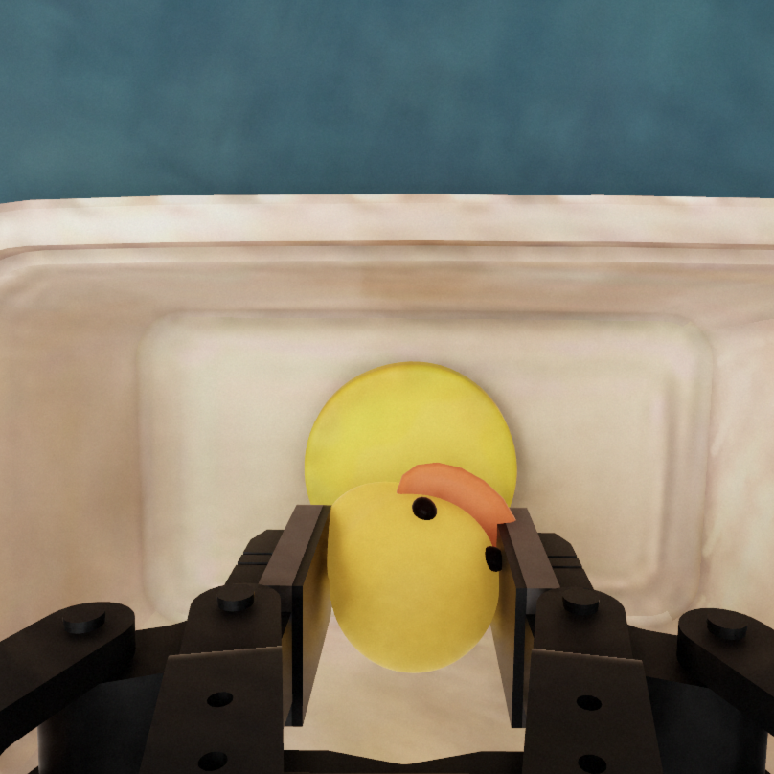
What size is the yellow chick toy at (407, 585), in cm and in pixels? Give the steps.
True size ≈ 3.4 cm
Edge pixels: (390, 669), (434, 462)
Size in pixels = √((434 - 390)² + (669 - 462)²) = 212 px
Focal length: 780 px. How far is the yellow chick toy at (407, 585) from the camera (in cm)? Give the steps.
Distance = focal length × true size / size in pixels = 780 × 3.4 / 212 = 12.5 cm
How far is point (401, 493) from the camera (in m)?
0.139
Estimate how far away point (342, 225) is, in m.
0.126
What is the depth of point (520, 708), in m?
0.116
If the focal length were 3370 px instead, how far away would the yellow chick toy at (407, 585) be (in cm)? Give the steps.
Distance = focal length × true size / size in pixels = 3370 × 3.4 / 212 = 54.0 cm
